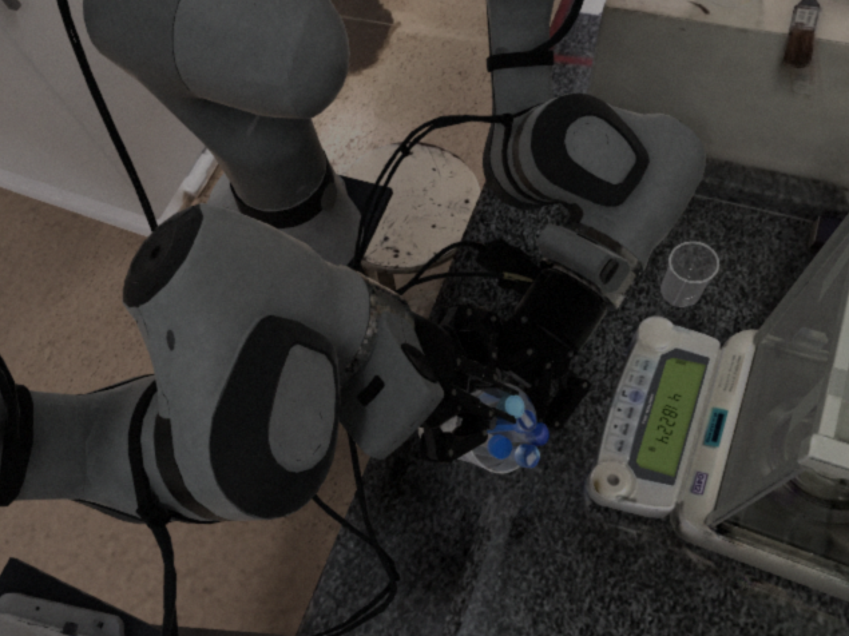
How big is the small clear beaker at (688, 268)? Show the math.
True size ~ 7.9 cm
Edge pixels: (667, 301), (706, 244)
Size in the image = sqrt((706 - 667)**2 + (301 - 244)**2) = 69 px
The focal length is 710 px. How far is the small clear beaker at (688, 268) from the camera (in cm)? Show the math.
Depth = focal length * true size / size in the image = 710 * 7.9 / 69 = 81.3 cm
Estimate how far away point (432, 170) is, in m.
1.42
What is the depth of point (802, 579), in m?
0.66
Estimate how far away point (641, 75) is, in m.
0.79
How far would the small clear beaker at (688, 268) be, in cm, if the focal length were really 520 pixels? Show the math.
Depth = focal length * true size / size in the image = 520 * 7.9 / 69 = 59.5 cm
